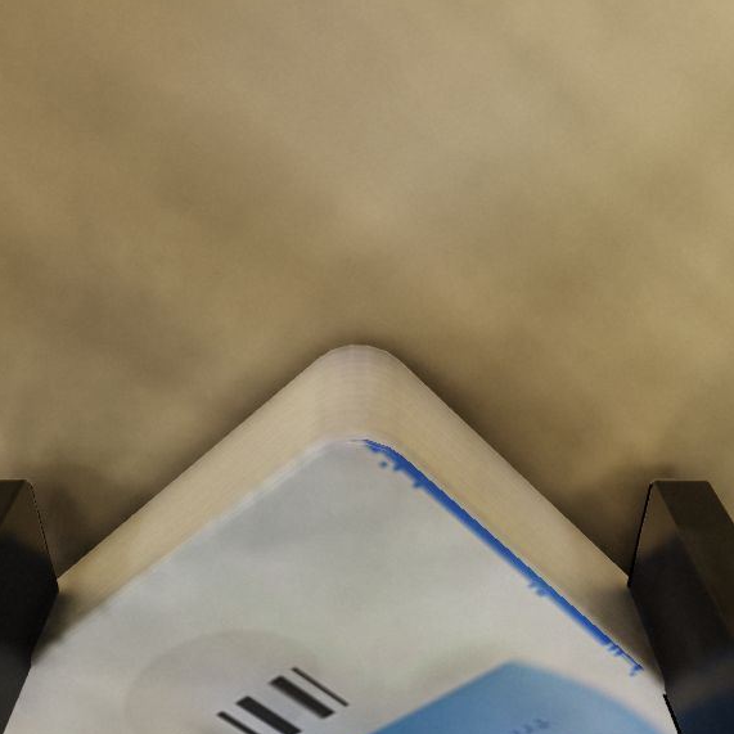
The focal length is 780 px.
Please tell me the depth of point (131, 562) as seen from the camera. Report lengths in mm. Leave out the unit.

93

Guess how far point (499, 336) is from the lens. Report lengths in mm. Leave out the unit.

93

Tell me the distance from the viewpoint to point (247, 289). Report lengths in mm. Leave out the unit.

90

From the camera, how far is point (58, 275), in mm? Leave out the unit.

89

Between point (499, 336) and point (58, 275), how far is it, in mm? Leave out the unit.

52

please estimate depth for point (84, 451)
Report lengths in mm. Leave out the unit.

101

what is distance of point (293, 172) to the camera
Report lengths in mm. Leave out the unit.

83

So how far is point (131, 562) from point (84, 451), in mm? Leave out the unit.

17

